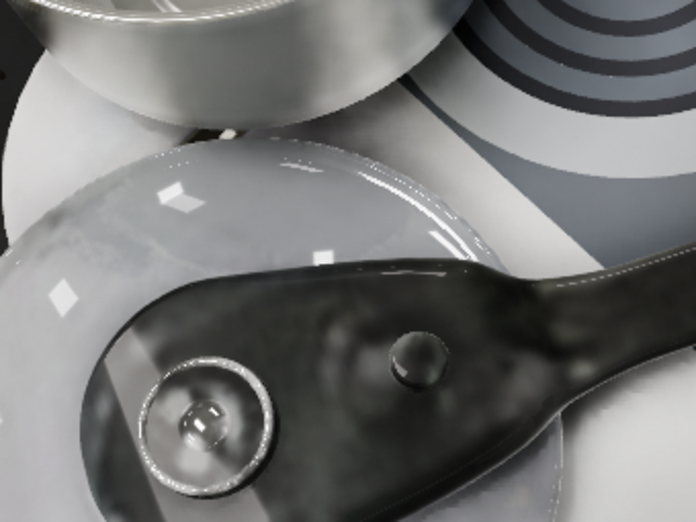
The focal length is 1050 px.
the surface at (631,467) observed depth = 20 cm
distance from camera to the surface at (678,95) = 23 cm
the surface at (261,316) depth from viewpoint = 20 cm
